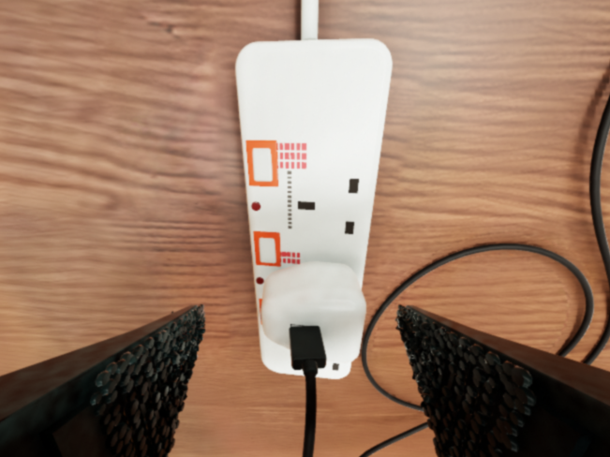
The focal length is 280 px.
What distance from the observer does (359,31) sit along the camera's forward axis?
5.29 inches

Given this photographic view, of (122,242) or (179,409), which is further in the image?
(122,242)

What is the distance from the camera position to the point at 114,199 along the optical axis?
162 millimetres

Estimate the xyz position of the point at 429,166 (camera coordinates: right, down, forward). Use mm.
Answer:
(70, -35, 165)

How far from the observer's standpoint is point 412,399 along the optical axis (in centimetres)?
26.4

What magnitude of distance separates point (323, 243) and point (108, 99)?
0.132 meters

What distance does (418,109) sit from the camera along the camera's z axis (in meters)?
0.151

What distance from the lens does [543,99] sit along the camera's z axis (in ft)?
0.502

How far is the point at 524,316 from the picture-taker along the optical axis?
0.727 ft

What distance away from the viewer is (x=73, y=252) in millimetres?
175

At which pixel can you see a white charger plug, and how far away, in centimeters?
[342, 318], 12.6 centimeters

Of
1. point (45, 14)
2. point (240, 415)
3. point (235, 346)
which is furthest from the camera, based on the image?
point (240, 415)

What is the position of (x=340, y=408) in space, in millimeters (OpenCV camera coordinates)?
(33, 175, 265)

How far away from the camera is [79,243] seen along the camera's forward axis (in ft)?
0.566

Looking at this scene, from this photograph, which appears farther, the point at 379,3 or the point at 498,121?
the point at 498,121

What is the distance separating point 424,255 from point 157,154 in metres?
0.176

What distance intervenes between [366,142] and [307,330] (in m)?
0.087

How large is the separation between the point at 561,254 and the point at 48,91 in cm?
31.8
